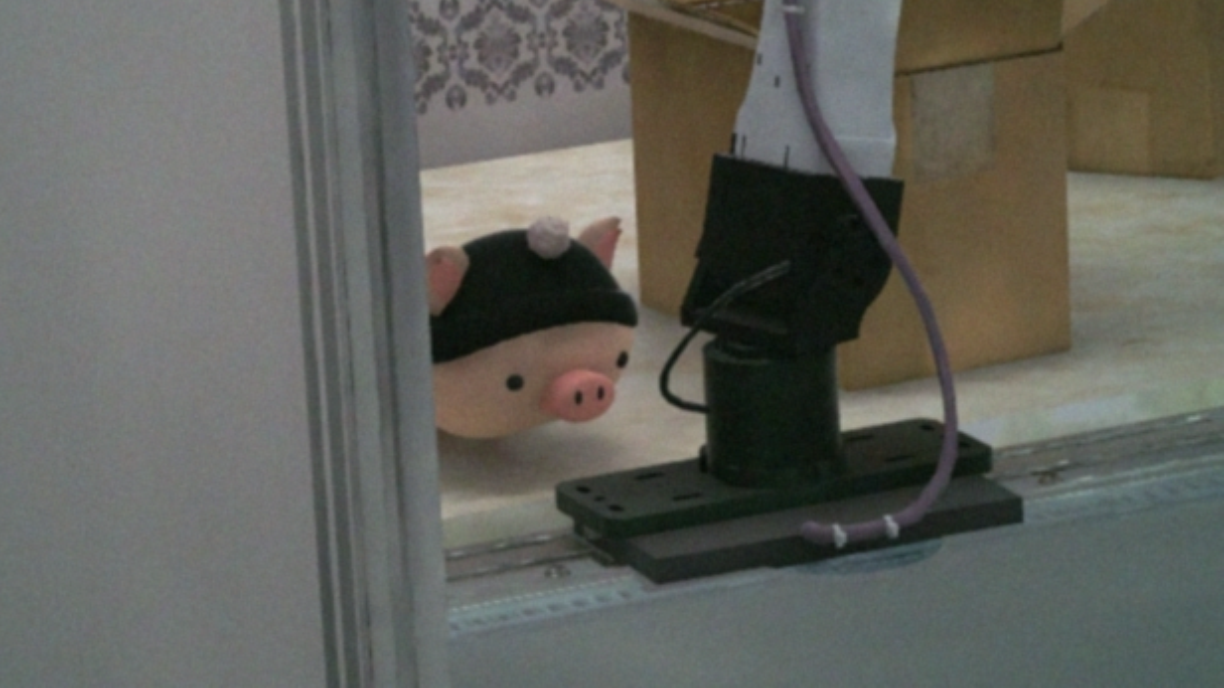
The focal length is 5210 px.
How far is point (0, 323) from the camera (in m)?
2.410
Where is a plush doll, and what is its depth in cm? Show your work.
Pixel: (503, 323)
Edges: (527, 228), (540, 425)
Size in the image = √((540 − 527)² + (425 − 228)²) = 197 px
Actual size ≈ 9.5 cm
Distance from the camera = focal length × actual size ÷ size in the image = 5210 × 9.5 ÷ 197 = 251.2 cm
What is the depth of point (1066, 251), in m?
2.676
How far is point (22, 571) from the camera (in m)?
2.437
